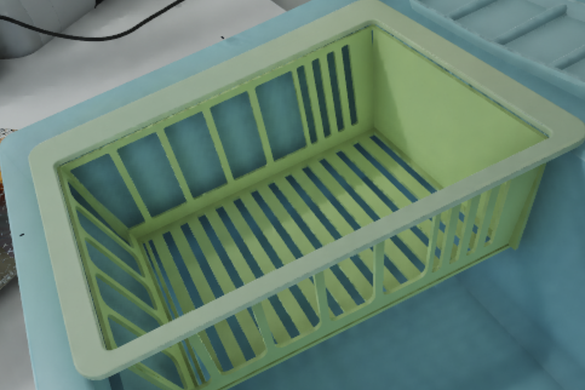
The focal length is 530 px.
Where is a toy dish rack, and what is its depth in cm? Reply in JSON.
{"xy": [465, 161], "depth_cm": 22.4}
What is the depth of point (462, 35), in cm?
22.4
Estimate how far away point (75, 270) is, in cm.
18.9
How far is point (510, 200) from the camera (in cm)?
19.5
